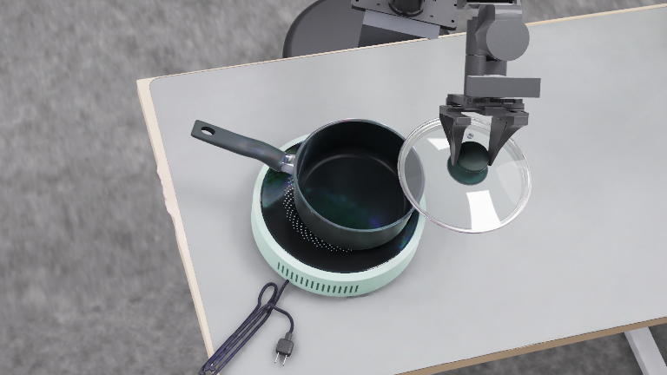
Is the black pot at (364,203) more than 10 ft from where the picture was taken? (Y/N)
N

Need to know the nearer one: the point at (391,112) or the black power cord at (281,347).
black power cord at (281,347)

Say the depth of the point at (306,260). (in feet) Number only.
5.0

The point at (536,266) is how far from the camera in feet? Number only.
5.4

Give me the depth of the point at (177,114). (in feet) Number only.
5.7

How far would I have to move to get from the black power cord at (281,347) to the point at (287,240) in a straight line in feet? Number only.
0.5

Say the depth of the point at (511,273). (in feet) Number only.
5.4

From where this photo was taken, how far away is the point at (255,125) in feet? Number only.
5.7

